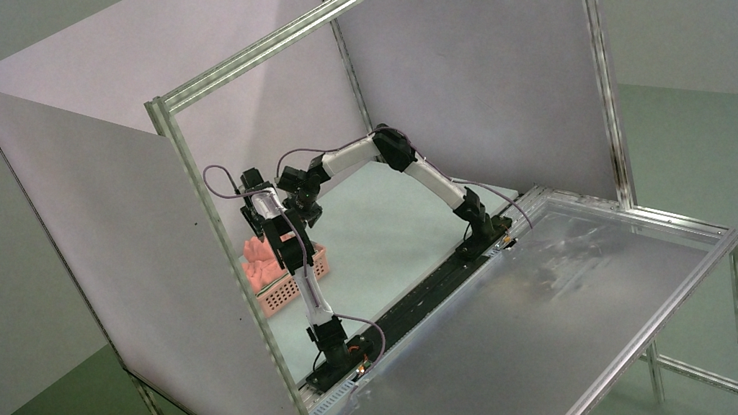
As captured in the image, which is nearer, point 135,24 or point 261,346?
point 261,346

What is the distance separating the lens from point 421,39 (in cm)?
279.8

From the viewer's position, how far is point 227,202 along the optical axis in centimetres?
291.9

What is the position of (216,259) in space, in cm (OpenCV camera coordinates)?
(-28.5, 9.6, 163.0)

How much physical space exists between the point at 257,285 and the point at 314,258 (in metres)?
0.20

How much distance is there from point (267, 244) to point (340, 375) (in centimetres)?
55.4

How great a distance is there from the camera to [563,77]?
8.093 ft

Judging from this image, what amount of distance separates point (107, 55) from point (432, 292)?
1.17m

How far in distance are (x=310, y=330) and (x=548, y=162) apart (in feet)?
3.14

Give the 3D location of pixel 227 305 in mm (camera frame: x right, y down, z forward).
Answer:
(-281, 195, 1731)

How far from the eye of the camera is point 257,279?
258.7 centimetres

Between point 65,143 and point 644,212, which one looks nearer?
point 65,143

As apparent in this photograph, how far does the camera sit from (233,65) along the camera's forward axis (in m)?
1.54

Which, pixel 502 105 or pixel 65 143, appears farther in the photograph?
pixel 502 105

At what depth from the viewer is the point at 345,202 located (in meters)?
3.09

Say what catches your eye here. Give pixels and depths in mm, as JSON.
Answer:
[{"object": "pink laundry basket", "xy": [269, 308], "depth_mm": 2603}]

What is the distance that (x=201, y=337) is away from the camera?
1.98 m

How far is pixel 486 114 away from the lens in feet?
9.11
